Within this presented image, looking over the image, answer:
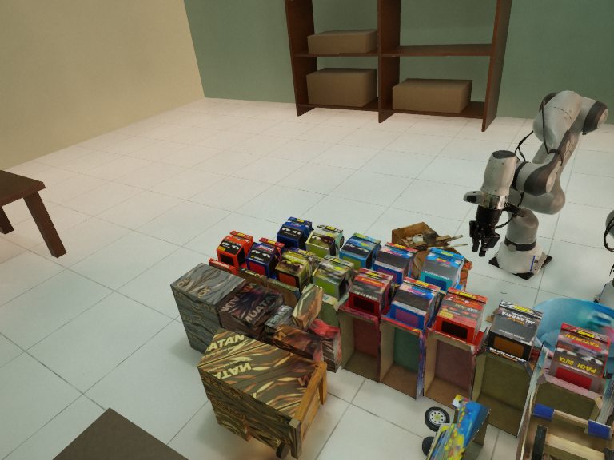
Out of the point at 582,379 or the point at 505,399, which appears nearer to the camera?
the point at 582,379

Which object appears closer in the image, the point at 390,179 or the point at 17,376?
the point at 17,376

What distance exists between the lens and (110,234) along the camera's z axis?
2.370m

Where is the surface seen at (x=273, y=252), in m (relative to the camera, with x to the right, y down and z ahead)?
(-0.117, 0.078, 1.434)

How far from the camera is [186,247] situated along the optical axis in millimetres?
2163

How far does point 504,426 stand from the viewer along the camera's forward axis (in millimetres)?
1167

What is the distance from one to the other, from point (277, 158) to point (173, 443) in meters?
2.258

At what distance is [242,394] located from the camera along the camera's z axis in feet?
3.487

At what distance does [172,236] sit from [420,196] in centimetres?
141.2

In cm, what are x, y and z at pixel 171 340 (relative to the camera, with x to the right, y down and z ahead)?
(-51.8, 42.3, 159.1)

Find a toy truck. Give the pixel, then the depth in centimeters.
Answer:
(405, 357), 134.7 centimeters

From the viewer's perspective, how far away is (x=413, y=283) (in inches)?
47.50

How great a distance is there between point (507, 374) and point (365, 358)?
442 mm

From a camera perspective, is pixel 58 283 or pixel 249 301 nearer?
pixel 249 301

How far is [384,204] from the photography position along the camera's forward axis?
7.754ft

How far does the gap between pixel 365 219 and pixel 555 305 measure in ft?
3.372

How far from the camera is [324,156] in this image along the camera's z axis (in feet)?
10.111

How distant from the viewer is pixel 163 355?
152.8 centimetres
